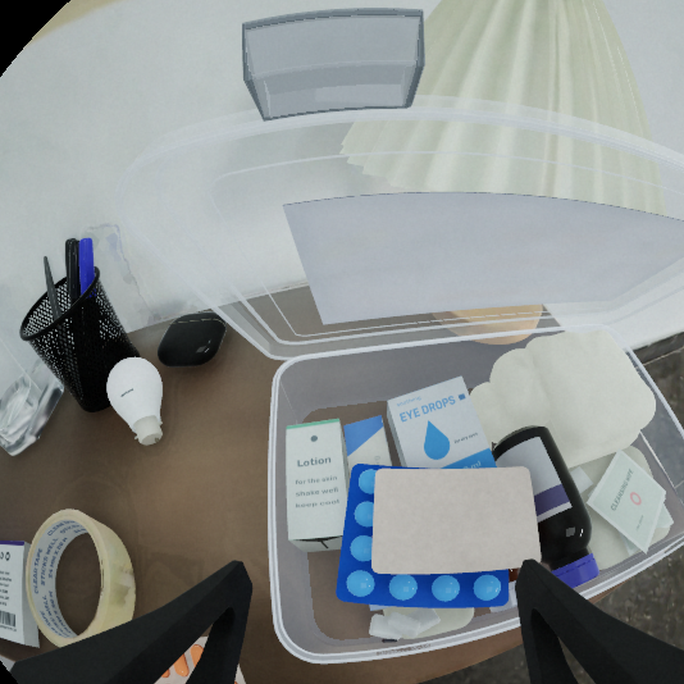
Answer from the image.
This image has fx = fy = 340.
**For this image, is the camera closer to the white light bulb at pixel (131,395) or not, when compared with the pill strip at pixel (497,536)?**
nope

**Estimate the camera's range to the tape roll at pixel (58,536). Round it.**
around 0.15 m

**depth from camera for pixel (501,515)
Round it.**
around 0.12 m

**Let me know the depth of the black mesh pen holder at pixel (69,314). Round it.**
around 0.19 m

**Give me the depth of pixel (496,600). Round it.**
around 0.10 m

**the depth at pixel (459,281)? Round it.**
around 0.13 m

